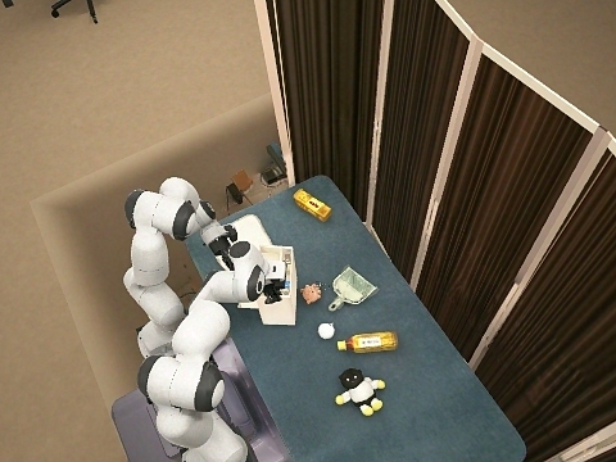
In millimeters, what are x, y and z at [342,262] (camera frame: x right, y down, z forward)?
(139, 128, 2258)

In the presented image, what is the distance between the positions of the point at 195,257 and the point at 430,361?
1024mm

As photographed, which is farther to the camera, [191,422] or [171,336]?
[171,336]

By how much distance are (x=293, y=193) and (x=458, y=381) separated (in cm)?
104.1

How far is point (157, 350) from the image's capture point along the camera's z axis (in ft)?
6.73

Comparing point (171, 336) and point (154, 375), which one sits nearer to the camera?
point (154, 375)

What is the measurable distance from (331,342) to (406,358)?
0.28m

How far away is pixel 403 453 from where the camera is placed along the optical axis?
1.86 m

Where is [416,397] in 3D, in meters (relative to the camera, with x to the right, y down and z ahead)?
(0.382, 0.585, 1.958)

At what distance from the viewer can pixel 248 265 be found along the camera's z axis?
163.4cm

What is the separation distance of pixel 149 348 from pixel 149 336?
0.140 feet

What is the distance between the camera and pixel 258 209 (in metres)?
2.42

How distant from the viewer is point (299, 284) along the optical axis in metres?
2.21

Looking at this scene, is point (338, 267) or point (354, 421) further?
point (338, 267)

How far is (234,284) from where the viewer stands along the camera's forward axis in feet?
5.33

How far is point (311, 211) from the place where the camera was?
7.758ft

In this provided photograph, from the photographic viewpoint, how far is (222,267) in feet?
7.45
